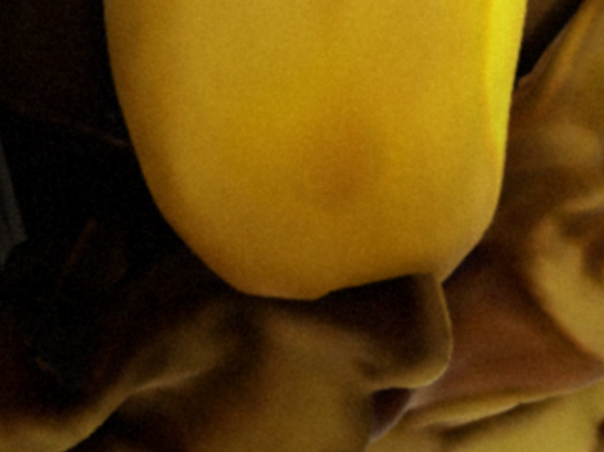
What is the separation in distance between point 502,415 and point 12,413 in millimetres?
101

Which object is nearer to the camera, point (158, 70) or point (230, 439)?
point (158, 70)

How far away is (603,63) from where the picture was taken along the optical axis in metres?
0.119

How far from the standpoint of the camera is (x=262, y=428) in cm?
12.5

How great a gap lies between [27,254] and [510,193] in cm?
8.9

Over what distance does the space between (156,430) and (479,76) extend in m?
0.088

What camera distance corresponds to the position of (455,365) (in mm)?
140

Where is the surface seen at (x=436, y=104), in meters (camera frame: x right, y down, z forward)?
(0.015, -0.013, 0.090)

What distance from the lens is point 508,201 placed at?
0.128m

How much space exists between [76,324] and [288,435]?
0.039 meters

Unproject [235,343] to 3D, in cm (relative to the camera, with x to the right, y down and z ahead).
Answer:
(-1.0, 1.8, 12.7)

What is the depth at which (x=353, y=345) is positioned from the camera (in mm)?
107

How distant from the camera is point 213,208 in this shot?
10.3cm

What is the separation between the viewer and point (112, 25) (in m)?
0.100

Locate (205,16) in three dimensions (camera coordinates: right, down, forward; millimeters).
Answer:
(-10, -22, 89)

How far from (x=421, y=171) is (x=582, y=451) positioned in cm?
10.7

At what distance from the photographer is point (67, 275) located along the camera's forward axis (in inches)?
5.44

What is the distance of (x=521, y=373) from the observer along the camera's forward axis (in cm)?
14.2
